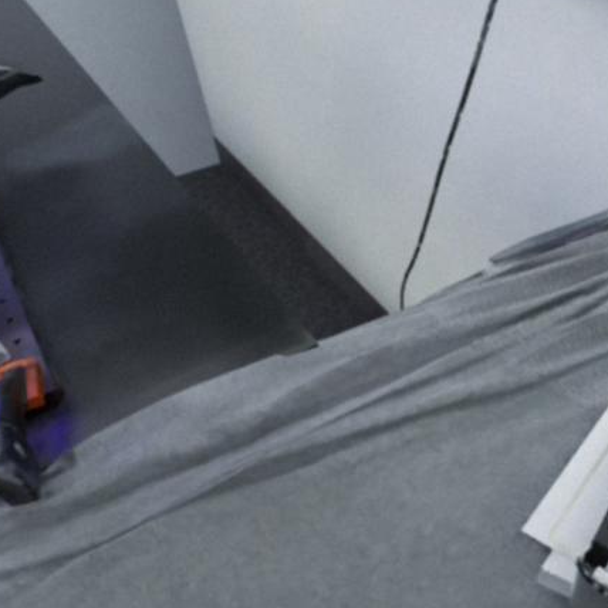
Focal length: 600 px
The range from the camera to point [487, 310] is 16.1 inches.
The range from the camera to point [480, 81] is 32.2 inches.
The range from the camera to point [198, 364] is 16.7 inches.
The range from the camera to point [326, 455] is 13.4 inches.
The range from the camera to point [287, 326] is 17.4 inches.
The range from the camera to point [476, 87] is 32.6 inches.
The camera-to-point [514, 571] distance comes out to 10.5 inches.
